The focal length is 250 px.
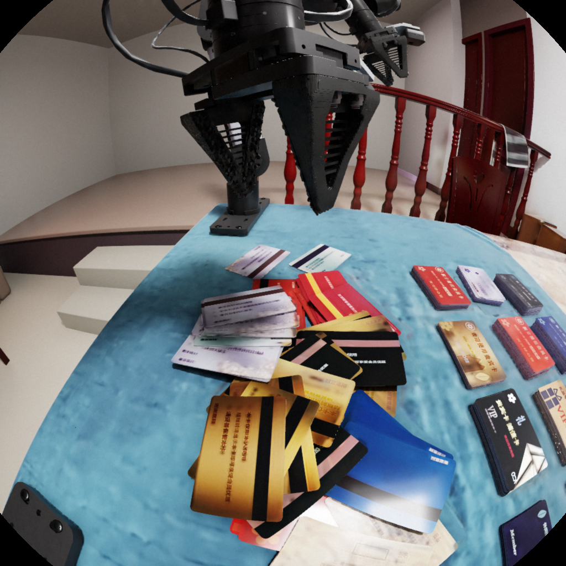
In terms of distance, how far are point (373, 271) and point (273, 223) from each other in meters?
0.22

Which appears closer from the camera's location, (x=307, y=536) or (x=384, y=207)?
(x=307, y=536)

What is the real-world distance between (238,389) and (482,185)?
144.4 cm

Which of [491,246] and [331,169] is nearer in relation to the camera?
[331,169]

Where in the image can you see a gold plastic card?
(242, 452)

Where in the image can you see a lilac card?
[256, 262]

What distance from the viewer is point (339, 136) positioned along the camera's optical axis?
0.12 m

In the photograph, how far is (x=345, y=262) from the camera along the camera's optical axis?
345mm

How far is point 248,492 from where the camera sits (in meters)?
0.11

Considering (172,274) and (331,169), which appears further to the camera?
(172,274)

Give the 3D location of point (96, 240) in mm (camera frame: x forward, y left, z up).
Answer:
(1473, 1369, 314)

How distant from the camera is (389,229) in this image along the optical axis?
0.46m

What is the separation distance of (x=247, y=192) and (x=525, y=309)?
1.274 feet

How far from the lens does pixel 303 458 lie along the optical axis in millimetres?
124

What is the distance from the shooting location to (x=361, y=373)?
0.18 m

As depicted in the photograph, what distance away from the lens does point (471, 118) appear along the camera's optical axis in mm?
935

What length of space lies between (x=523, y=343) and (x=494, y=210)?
1270 mm

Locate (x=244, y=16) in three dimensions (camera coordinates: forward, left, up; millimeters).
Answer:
(75, 20, 135)

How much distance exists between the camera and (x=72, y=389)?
6.07 inches
